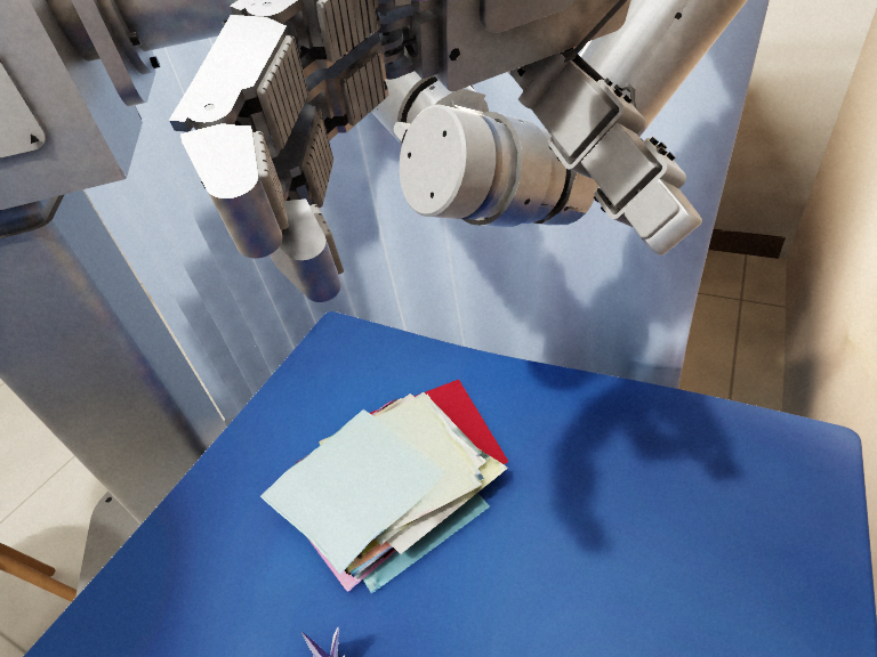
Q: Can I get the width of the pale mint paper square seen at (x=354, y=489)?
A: 139 millimetres
